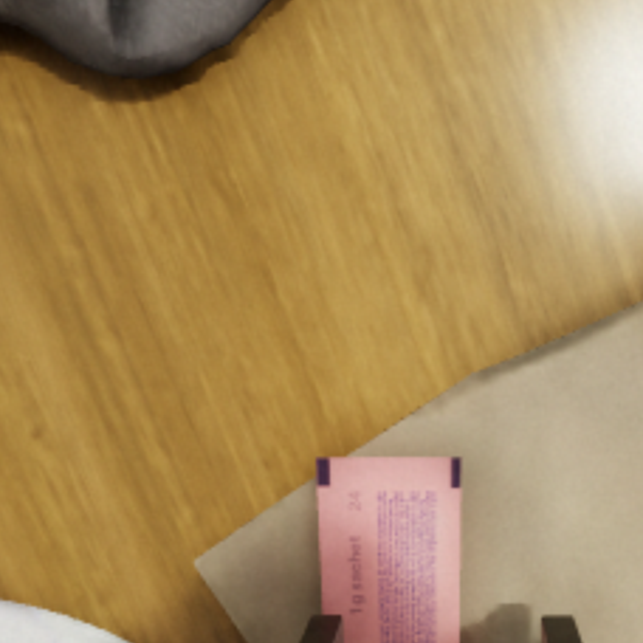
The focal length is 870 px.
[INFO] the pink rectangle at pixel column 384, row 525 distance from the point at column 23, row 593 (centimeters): 9
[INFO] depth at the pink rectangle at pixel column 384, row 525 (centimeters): 21
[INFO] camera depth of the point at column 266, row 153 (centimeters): 21
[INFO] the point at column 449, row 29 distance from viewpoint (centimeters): 21
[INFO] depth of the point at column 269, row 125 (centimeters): 21
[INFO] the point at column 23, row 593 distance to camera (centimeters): 23
